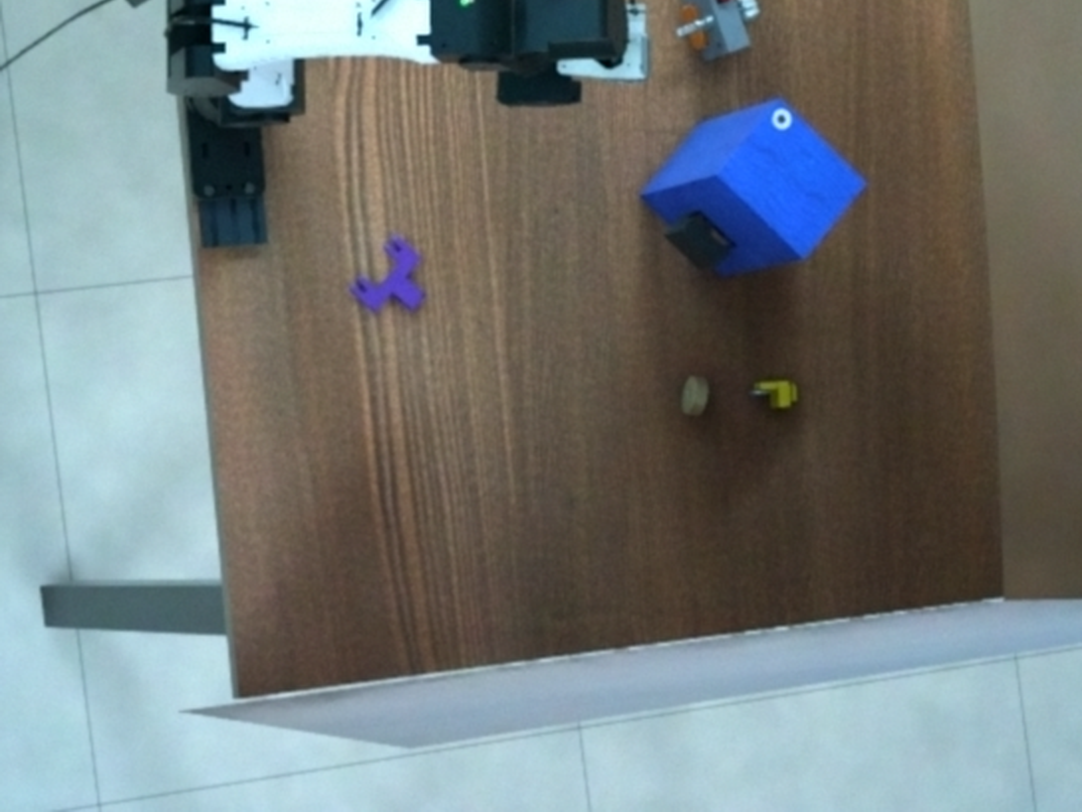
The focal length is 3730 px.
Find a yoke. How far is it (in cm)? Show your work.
Location: (405, 267)
Endpoints: (371, 309), (418, 254)
Size in the image = sqrt((418 - 371)^2 + (309 - 254)^2) = 72 px
True size: about 7.0 cm
Distance from the camera = focal length * true size / size in the image = 3730 * 7.0 / 72 = 362.6 cm
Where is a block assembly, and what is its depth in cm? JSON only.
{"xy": [723, 36], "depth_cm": 360.3}
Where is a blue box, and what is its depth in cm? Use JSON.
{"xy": [747, 193], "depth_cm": 345.6}
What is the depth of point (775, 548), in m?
3.66
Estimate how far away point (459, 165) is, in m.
3.57
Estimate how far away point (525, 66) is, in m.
3.11
